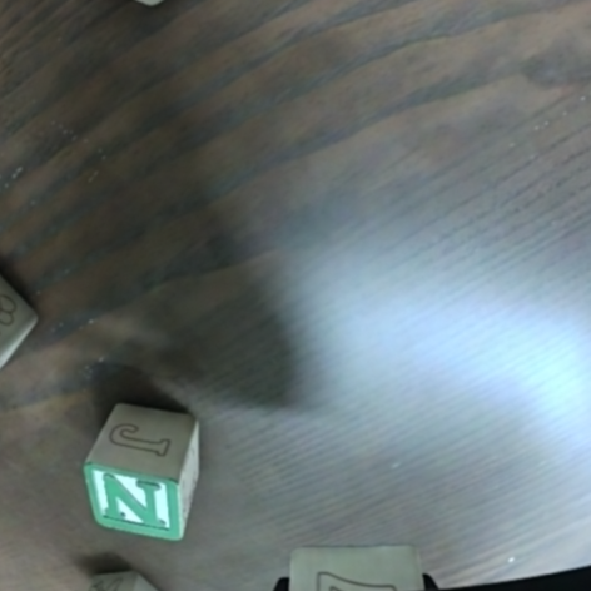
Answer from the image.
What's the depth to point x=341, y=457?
159 mm

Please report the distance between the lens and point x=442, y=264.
129 mm

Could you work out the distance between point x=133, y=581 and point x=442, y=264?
193 mm

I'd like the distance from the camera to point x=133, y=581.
190 mm

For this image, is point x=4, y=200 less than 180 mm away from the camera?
Yes

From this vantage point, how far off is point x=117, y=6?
104 mm

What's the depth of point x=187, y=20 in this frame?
106 mm

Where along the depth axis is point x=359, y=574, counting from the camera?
95 mm

